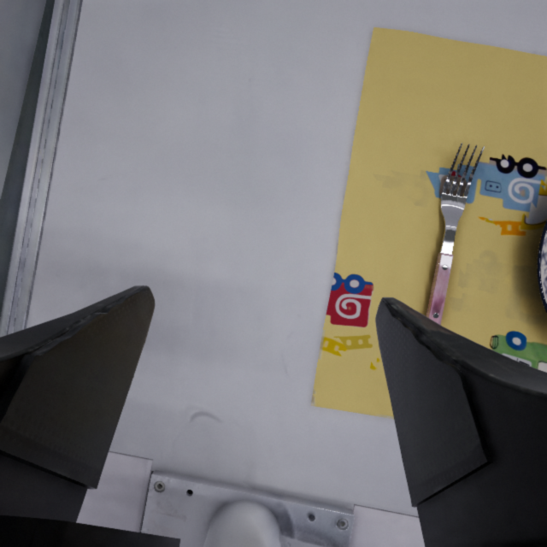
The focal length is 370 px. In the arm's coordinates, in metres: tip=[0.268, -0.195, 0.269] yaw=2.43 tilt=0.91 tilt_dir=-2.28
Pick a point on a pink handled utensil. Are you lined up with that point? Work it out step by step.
Pink handled utensil: pixel (453, 203)
Spot straight below the gripper: (276, 275)
Gap right in the picture ≈ 0.165 m
Gap up in the picture ≈ 0.074 m
Picture right, in the arm's axes = (cos(yaw), sin(yaw)) = (cos(2.43), sin(2.43)) = (-0.757, 0.653)
Picture up, in the arm's axes = (-sin(yaw), cos(yaw)) = (-0.653, -0.757)
Move = gap right × picture right + gap up × picture up = 0.165 × (-0.757, 0.653) + 0.074 × (-0.653, -0.757) = (-0.173, 0.052) m
Goal = tip + move = (0.268, -0.195) + (-0.173, 0.052) = (0.095, -0.143) m
Distance to move = √((-0.173)² + 0.052²) = 0.181 m
Lined up (within 0.02 m)? 0.181 ≥ 0.02, so no
